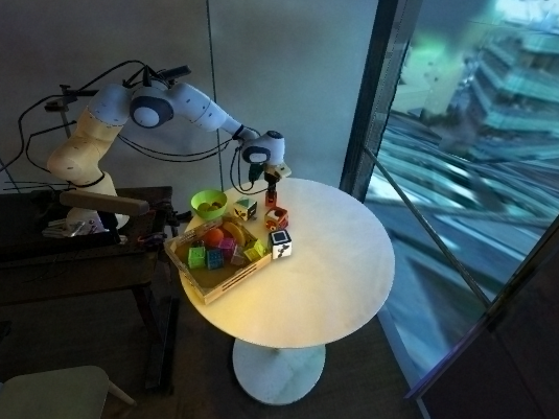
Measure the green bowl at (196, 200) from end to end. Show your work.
Physical size: about 15.7 cm
Endpoints: (194, 211), (226, 195)
Apparent size = sqrt((226 - 194)^2 + (211 - 195)^2) = 36 px
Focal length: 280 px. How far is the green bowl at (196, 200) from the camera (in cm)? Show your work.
Depth = focal length * physical size / apparent size = 280 * 15.7 / 36 = 122.1 cm
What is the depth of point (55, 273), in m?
1.011
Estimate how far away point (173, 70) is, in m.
1.262
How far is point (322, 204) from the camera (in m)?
1.464
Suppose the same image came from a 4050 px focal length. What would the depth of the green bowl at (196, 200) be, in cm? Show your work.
Depth = focal length * physical size / apparent size = 4050 * 15.7 / 36 = 1766.2 cm
